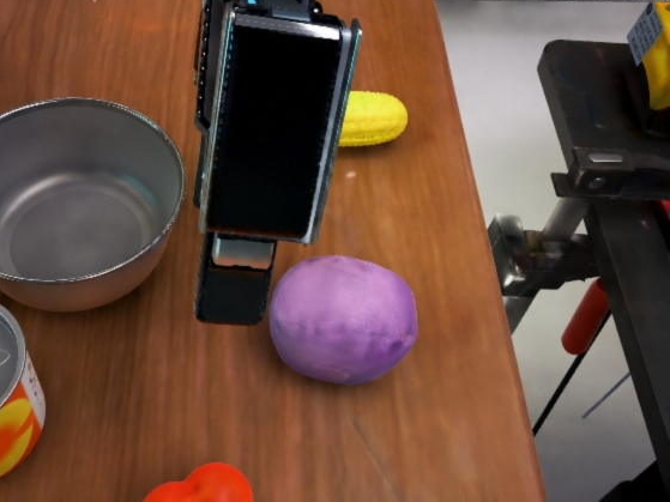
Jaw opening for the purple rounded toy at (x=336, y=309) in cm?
Just about 6.7 cm.

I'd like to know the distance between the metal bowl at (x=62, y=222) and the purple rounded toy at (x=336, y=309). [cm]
I get 17.1 cm.

